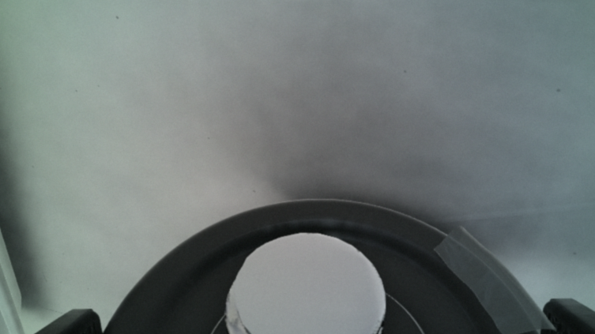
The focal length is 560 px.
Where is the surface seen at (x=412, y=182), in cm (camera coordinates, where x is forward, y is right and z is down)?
(13.3, 2.7, 0.4)

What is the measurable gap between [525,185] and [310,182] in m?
0.05

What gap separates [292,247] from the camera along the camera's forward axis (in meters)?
0.10

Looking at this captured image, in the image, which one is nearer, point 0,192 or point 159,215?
point 159,215

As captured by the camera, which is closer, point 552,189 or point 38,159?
point 552,189

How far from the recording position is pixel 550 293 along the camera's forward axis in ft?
0.46

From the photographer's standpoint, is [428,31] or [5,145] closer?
[428,31]

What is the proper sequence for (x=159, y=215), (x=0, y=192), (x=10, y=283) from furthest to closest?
(x=10, y=283)
(x=0, y=192)
(x=159, y=215)

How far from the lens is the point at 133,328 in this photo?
11.8cm

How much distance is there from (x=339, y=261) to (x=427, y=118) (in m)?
0.04

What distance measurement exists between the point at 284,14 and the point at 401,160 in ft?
0.14

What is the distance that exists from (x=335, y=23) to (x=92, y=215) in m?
0.14

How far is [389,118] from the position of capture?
122mm

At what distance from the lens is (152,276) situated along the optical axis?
127 mm

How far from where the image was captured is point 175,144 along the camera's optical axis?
159mm

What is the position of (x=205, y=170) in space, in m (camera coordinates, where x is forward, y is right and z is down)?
(0.162, -0.027, 0.001)

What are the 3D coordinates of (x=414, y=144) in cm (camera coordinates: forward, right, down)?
(12.5, 2.6, -0.5)

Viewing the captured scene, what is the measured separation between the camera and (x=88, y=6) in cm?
13.4

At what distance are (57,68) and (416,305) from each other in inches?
4.50

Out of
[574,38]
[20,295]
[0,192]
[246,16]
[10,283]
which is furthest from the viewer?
[20,295]

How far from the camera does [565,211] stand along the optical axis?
12.1 cm

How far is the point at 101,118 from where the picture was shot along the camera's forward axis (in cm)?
16.4
